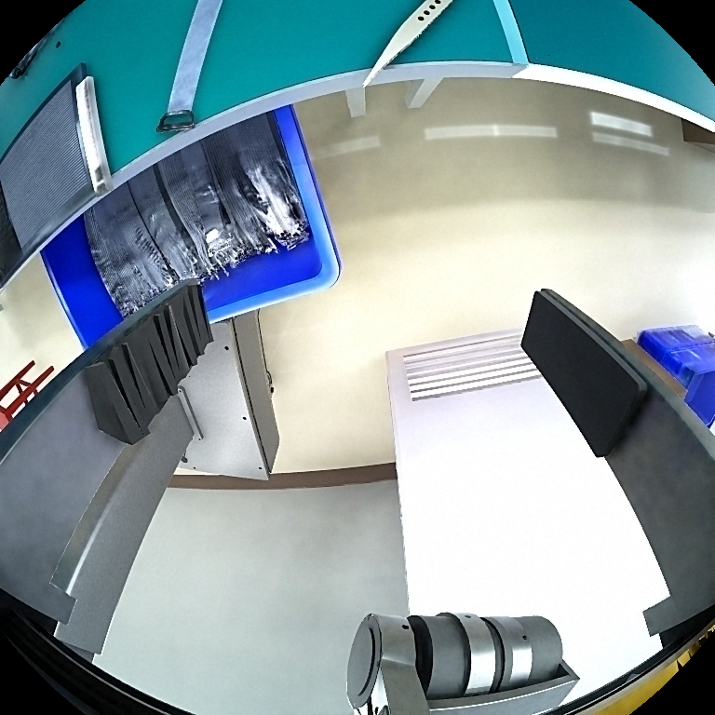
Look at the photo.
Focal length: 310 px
### How far back from the lens is the long flat strip at <186, 87>?
10.5 cm

### What distance separates the off-white tweezers at <411, 26> from the camera?
8.8 cm

### What's the z-distance of the spot at <667, 224> from the camera?
73.1 cm

### Need depth of the spot at <276, 448> from the camera.
94.6 cm

